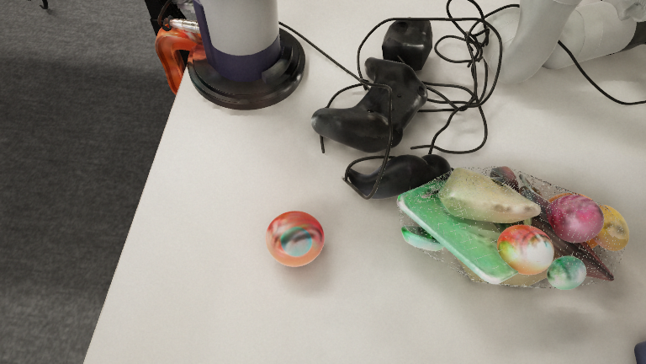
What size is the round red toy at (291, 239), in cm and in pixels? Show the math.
Real size ≈ 5.9 cm
Edge pixels: (269, 251), (321, 225)
Apparent size = √((321 - 269)² + (251 - 225)²) = 58 px
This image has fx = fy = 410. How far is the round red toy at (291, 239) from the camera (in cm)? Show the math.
Depth = focal length × real size / apparent size = 410 × 5.9 / 58 = 41.7 cm
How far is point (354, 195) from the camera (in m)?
0.490
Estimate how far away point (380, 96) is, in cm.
50.7
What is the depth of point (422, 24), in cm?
56.3
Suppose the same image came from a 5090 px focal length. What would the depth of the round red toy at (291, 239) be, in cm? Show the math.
Depth = focal length × real size / apparent size = 5090 × 5.9 / 58 = 517.8 cm
